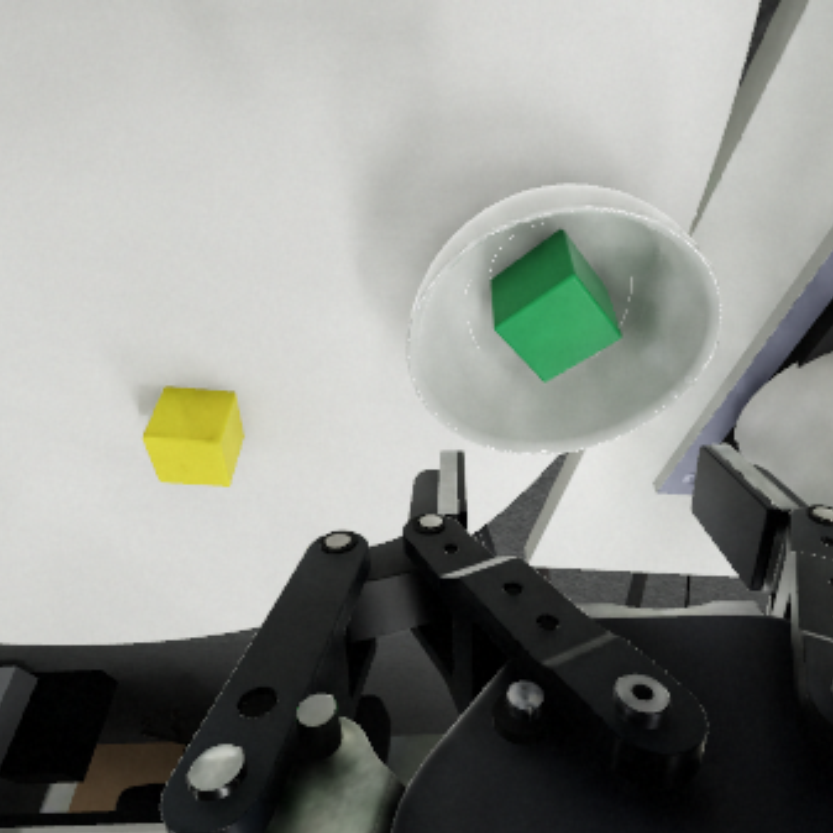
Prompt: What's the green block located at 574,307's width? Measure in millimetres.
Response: Around 63 mm across.

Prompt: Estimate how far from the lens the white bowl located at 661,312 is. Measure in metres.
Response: I'd estimate 0.32 m.

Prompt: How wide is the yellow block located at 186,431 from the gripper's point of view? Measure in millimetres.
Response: My estimate is 65 mm.

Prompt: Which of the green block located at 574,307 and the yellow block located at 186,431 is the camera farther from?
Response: The more distant is the yellow block.

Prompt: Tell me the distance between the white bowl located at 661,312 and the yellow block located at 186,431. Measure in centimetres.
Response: 30 cm or so.

